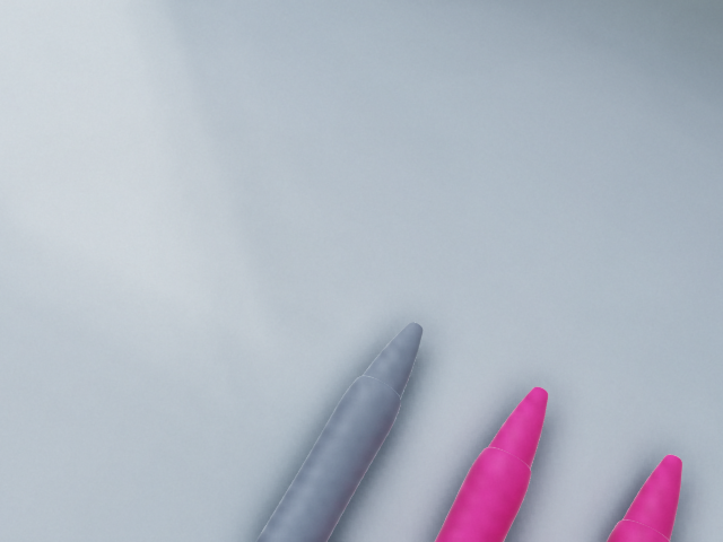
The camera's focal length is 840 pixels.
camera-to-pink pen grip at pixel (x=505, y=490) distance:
15.9 cm.
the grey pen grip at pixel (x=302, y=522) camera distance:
15.5 cm.
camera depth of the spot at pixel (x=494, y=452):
16.4 cm.
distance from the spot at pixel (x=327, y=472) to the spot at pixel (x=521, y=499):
3.8 cm.
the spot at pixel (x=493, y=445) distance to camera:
16.7 cm.
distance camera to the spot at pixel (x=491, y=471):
16.1 cm.
